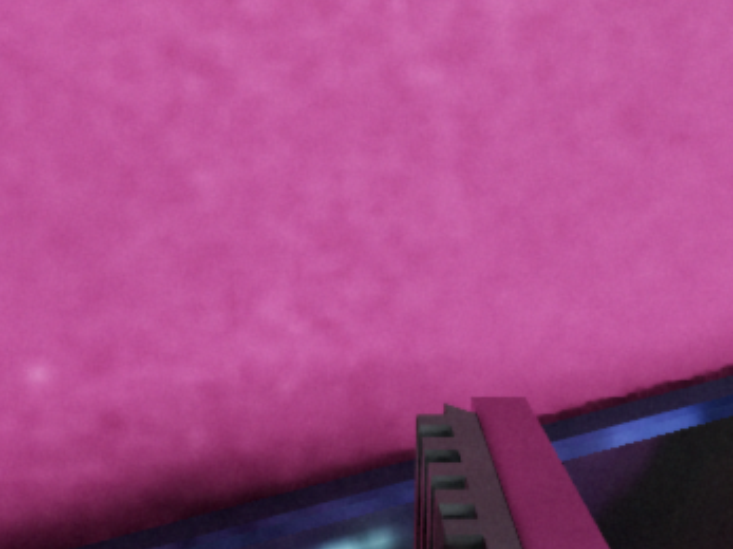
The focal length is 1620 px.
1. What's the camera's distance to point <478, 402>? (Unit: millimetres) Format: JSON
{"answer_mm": 107}
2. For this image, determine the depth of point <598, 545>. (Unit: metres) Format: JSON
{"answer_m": 0.087}
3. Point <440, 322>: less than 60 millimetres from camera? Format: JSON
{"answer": false}
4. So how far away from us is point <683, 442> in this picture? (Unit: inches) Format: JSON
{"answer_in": 5.4}
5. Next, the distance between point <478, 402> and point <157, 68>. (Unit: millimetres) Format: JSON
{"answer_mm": 36}
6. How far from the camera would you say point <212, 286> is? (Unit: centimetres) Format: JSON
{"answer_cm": 12.7}
